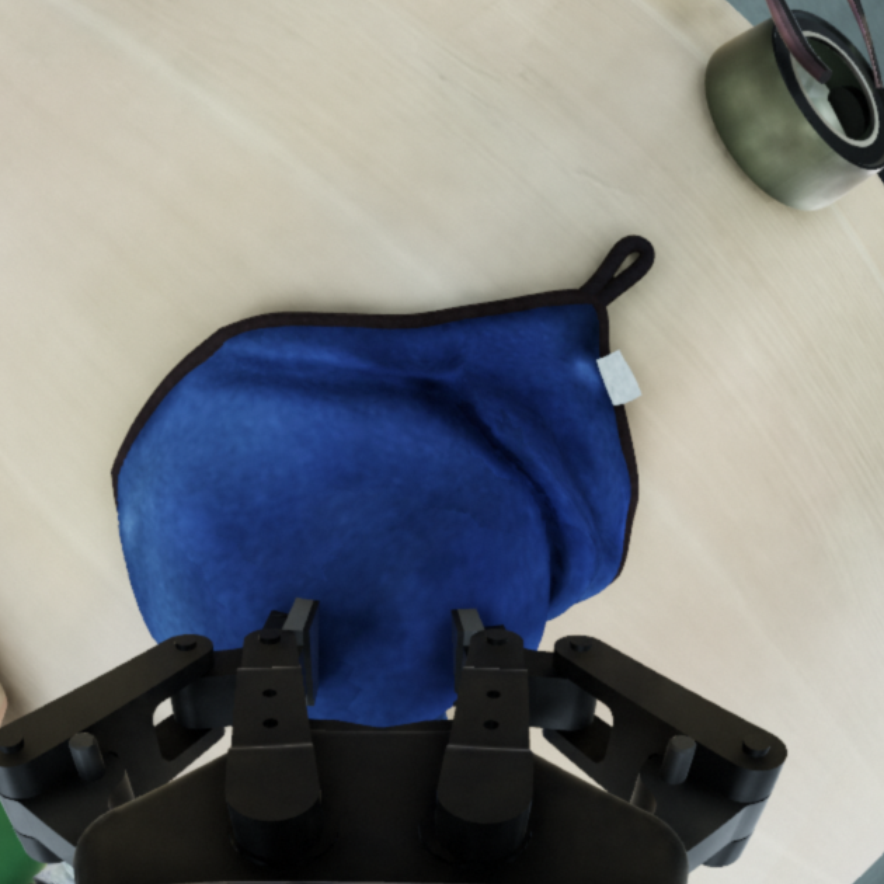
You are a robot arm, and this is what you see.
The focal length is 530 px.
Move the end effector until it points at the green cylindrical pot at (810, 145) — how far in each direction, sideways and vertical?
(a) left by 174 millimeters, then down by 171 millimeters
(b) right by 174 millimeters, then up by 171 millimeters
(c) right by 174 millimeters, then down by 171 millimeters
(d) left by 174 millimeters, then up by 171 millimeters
b
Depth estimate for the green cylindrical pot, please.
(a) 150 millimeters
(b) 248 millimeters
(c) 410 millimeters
a
